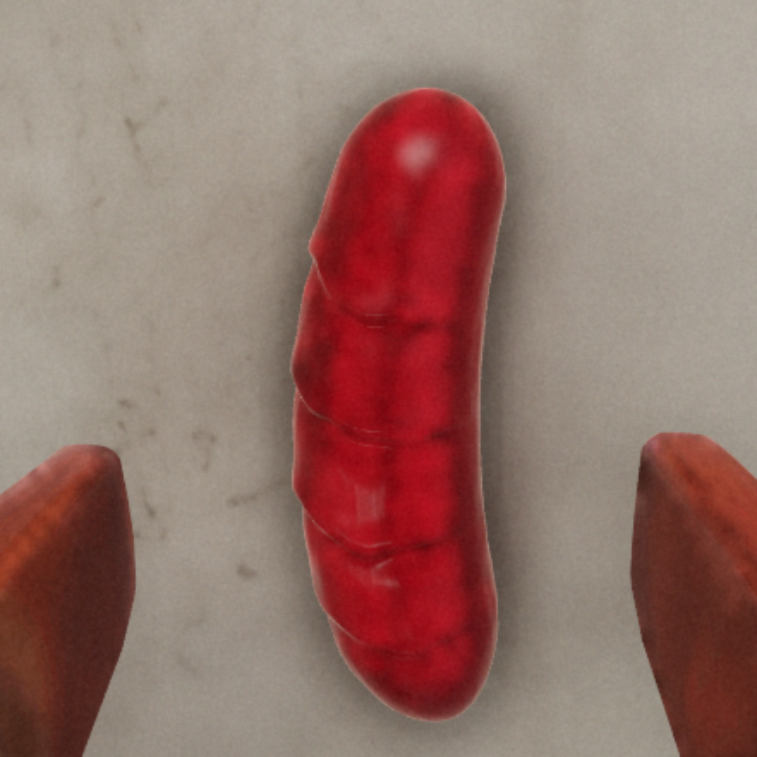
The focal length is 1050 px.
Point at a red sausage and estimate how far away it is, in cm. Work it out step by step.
Pixel: (395, 491)
Edges: (389, 708), (401, 92)
Apparent size = √((401 − 389)² + (708 − 92)²) = 616 px
Actual size ≈ 9.0 cm
Depth = focal length × actual size / apparent size = 1050 × 9.0 / 616 = 15.3 cm
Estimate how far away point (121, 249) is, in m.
0.173
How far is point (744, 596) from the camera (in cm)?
9.0
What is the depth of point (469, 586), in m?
0.154
